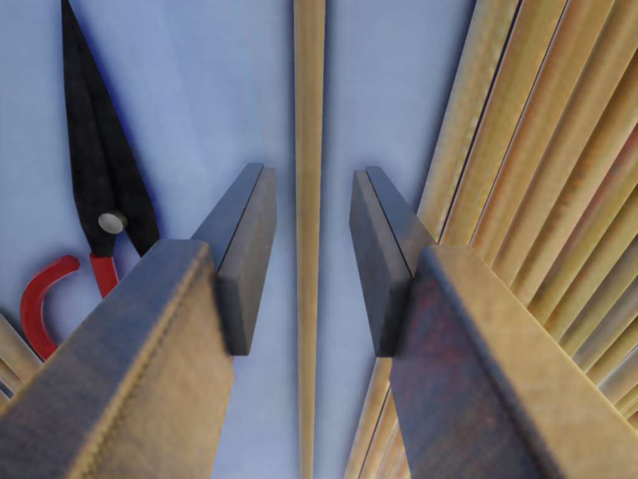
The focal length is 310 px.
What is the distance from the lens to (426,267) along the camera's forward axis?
3.8 centimetres

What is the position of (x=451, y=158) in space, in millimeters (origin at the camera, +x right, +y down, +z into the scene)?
(40, -25, 93)

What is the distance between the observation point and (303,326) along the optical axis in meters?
0.13

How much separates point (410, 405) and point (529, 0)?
0.10 m

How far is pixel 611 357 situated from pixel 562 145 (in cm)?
11.9

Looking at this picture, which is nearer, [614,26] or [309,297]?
[614,26]

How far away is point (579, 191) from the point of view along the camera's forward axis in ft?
0.33

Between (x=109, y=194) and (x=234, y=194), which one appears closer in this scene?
(x=234, y=194)

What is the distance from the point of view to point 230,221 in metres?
0.06

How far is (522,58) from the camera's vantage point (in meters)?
0.08

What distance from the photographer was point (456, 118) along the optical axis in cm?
8.8

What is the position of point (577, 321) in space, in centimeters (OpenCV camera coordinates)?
(11.4, 3.6, 13.5)

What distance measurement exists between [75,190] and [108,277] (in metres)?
0.04

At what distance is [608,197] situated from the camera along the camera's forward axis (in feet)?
0.33

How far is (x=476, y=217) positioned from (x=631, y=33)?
0.189ft

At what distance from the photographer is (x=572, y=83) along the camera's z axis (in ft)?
0.27

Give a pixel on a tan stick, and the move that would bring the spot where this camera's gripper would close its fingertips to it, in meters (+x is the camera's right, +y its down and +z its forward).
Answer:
(466, 115), offset (0.043, -0.023, -0.002)

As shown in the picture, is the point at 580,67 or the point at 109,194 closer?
the point at 580,67

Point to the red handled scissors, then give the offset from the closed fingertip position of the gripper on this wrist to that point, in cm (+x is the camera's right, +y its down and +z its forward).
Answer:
[90, 106], offset (-6.5, -2.6, 0.0)
